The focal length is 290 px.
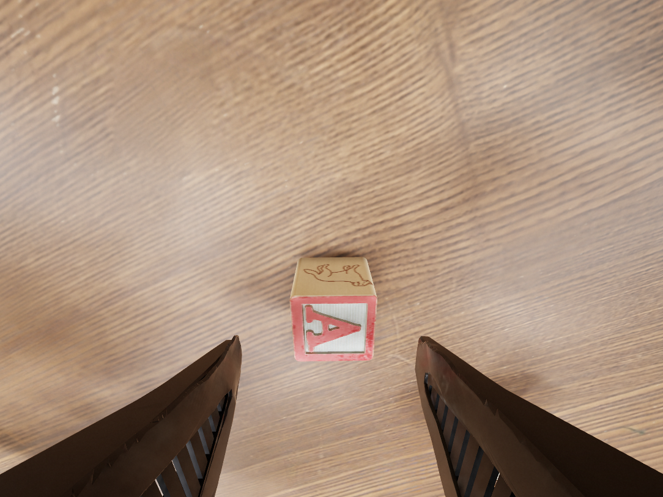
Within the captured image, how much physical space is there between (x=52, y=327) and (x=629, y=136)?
255 mm

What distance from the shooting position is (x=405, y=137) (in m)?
0.106

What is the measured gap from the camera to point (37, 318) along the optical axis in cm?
13.7

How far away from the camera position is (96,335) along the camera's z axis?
14.1 cm

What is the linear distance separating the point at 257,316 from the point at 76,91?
0.347 feet

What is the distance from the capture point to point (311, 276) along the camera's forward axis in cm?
11.0

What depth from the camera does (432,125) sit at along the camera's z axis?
0.105 metres

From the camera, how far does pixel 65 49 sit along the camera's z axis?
0.094 meters

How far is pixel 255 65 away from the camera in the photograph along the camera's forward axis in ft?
0.318

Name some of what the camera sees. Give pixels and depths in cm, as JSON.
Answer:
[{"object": "red topped cube", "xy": [342, 327], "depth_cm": 10.3}]

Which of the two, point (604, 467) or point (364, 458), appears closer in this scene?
point (604, 467)

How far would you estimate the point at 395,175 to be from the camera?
11.2 centimetres

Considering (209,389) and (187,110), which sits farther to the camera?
(187,110)

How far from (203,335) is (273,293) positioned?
0.144 feet

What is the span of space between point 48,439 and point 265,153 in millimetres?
221

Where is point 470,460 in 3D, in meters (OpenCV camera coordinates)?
(0.030, 0.046, 0.062)

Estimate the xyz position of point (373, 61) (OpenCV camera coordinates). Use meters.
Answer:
(0.013, -0.060, 0.097)

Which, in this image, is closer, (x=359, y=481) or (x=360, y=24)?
(x=360, y=24)
